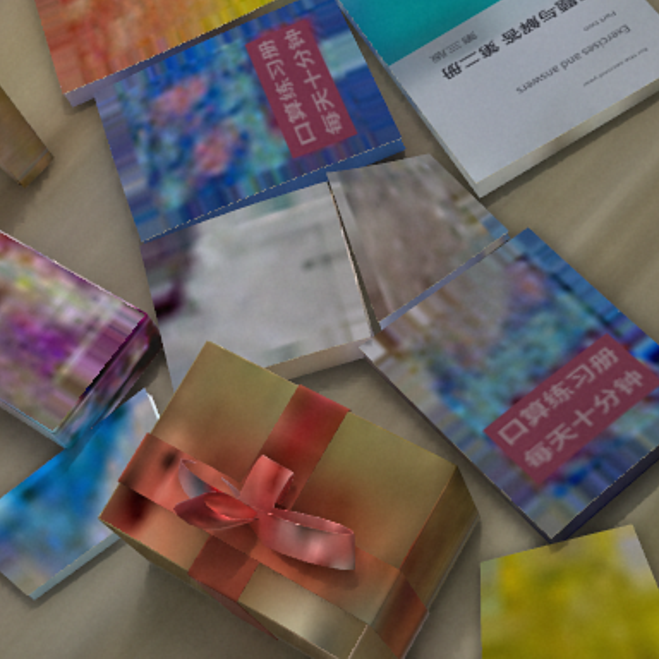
Q1. Estimate the camera's range to the small patterned box at (50, 325).
A. 4 ft
B. 6 ft
C. 9 ft
A1. A

Q2. Does a 0.4 ft opening suffice to grasp the blue paperback book at (527, 423) across its width?
A. Yes
B. No
A2. B

Q3. Which of these two is further from the camera: the teal white notebook, the gift box at (323, 568)?
A. the teal white notebook
B. the gift box
A3. A

